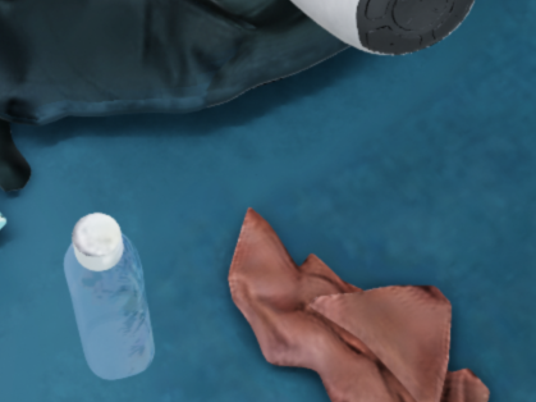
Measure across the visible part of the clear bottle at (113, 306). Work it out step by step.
Real span ≈ 4.7 cm
Opposite edges: (75, 314), (146, 300)
Span in pixels = √((146 − 75)² + (314 − 300)²) = 72 px
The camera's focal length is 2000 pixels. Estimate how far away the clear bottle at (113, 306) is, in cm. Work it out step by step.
Distance from the camera = focal length × real span ÷ span in pixels = 2000 × 4.7 ÷ 72 = 130.6 cm
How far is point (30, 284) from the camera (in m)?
1.434
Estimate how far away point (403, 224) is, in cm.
142.5
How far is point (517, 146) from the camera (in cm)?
144.4
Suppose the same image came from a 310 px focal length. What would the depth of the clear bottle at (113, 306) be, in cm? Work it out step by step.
Distance from the camera = focal length × real span ÷ span in pixels = 310 × 4.7 ÷ 72 = 20.2 cm
